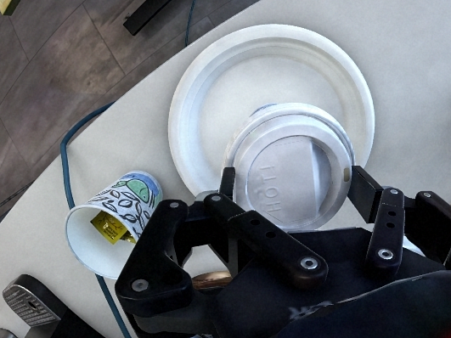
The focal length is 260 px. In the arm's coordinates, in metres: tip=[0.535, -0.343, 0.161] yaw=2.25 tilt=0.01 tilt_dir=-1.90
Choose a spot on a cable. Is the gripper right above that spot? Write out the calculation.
Cable: at (73, 130)
Spot straight below the gripper: (274, 135)
Gap right in the picture ≈ -0.272 m
Gap up in the picture ≈ -0.006 m
Picture right, in the arm's axes = (cos(yaw), sin(yaw)) = (cos(2.25), sin(2.25)) = (-0.628, 0.778)
Picture up, in the arm's axes = (-sin(yaw), cos(yaw)) = (-0.778, -0.628)
Move = gap right × picture right + gap up × picture up = -0.272 × (-0.628, 0.778) + (-0.006) × (-0.778, -0.628) = (0.175, -0.208) m
Goal = tip + move = (0.535, -0.343) + (0.175, -0.208) = (0.710, -0.551) m
Length of the move = √(0.175² + (-0.208)²) = 0.272 m
Lined up (within 0.02 m)? 0.272 ≥ 0.02, so no
